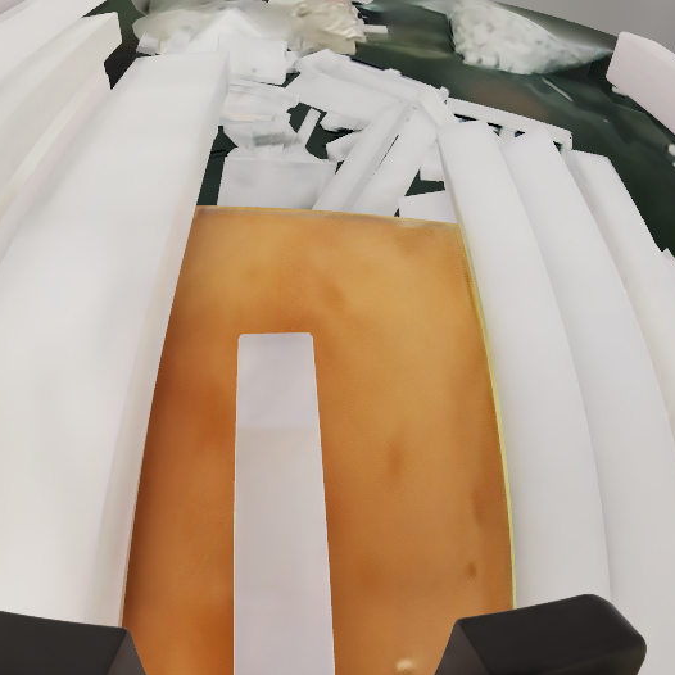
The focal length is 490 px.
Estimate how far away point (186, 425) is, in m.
0.240
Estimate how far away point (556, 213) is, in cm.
33.5
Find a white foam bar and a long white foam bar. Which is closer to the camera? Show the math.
White foam bar: at (282, 548), depth ~ 14.4 cm
Long white foam bar: at (653, 78), depth ~ 26.0 cm
Depths: 14.4 < 26.0
Closer to the camera: white foam bar
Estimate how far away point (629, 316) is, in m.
0.264
